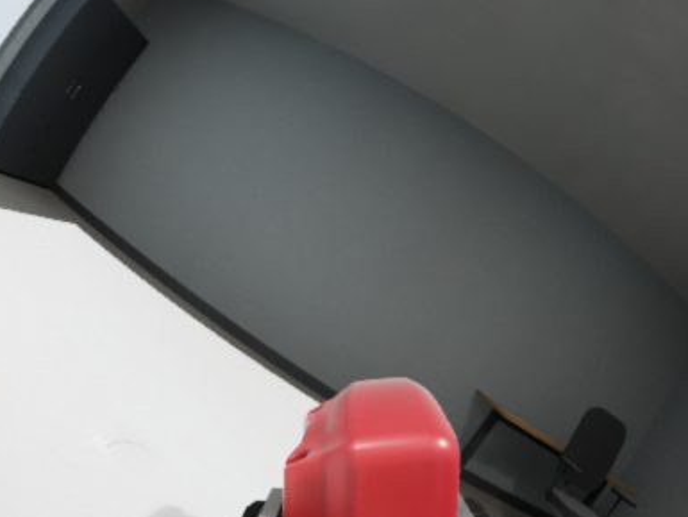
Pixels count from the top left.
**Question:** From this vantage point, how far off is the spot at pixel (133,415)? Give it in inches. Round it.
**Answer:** around 11 inches

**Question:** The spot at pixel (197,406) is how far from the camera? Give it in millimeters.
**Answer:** around 373 millimeters

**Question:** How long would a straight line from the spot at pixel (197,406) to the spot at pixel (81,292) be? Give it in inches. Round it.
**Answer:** around 9 inches

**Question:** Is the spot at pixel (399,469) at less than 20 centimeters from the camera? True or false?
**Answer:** true

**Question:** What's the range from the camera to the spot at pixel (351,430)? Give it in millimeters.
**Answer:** around 97 millimeters

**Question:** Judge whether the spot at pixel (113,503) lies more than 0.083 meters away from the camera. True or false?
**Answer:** true

